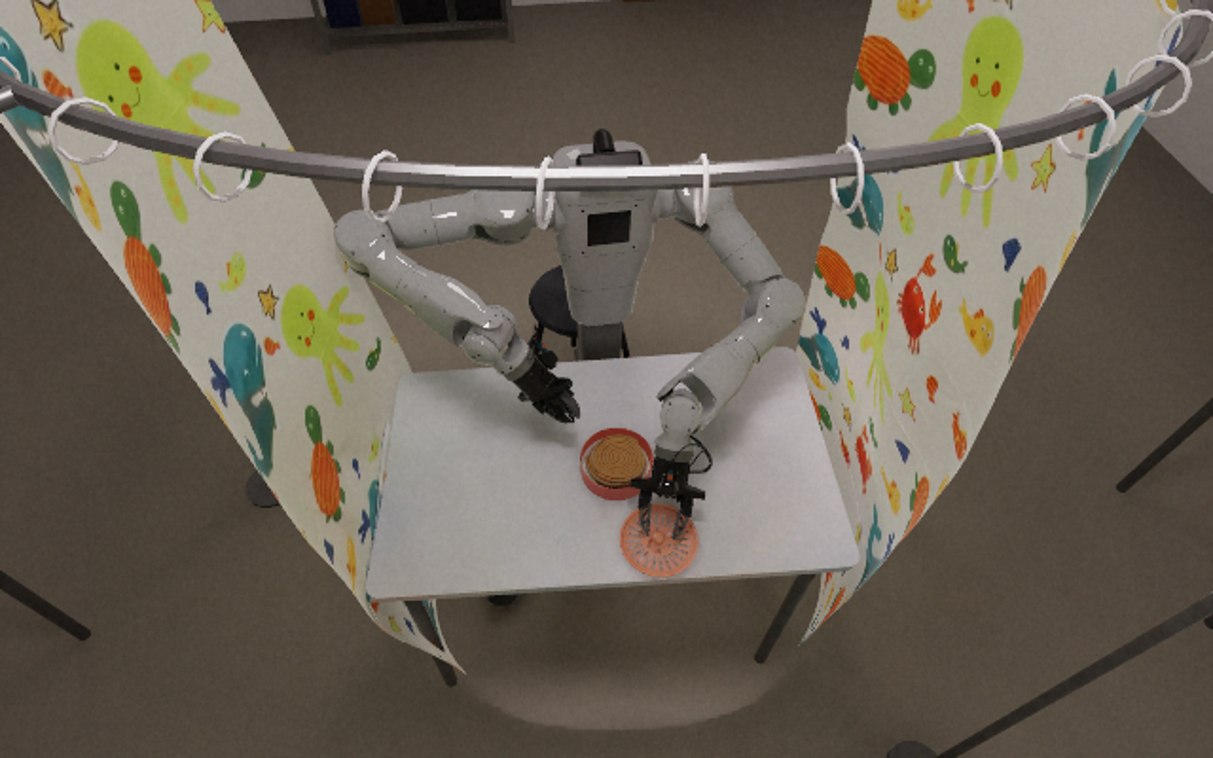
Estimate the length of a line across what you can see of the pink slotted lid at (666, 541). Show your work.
Real size ≈ 16.3 cm
Edges: (620, 541), (699, 541)
Size in the image = 699 - 620 = 79 px
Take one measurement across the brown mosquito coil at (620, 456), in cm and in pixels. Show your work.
Real size ≈ 11.3 cm
Edges: (596, 469), (641, 447)
Size in the image = √((641 - 596)² + (469 - 447)²) = 50 px
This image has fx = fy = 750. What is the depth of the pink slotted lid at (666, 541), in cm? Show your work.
Depth = focal length · real size / size in the image = 750 · 16.3 / 79 = 154.7 cm
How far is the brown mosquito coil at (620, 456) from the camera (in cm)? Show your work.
Depth = focal length · real size / size in the image = 750 · 11.3 / 50 = 169.5 cm
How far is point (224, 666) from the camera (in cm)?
208.7
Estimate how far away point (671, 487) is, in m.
1.412
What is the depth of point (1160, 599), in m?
2.257
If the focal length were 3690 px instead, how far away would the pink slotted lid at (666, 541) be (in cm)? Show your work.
Depth = focal length · real size / size in the image = 3690 · 16.3 / 79 = 761.4 cm
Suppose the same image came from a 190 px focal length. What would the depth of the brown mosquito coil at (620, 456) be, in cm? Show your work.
Depth = focal length · real size / size in the image = 190 · 11.3 / 50 = 42.9 cm
